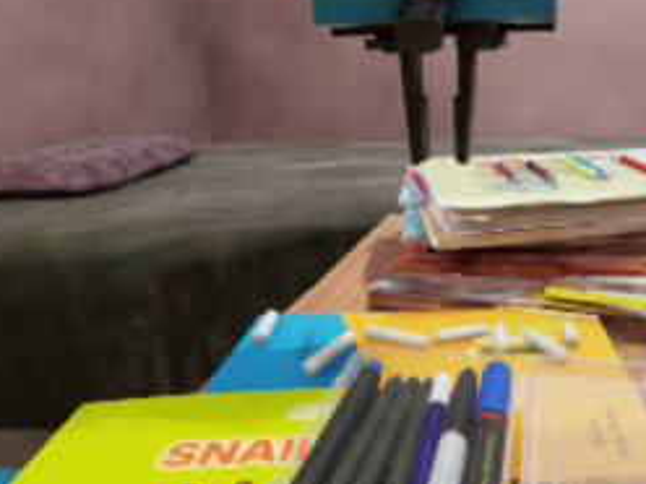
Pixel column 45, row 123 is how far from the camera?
around 83.1 inches
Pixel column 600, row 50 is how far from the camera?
around 70.6 inches
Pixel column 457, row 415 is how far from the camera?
around 9.6 inches
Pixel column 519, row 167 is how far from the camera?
around 19.1 inches
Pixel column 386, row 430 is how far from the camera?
around 9.8 inches
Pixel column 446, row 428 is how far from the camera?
around 9.4 inches
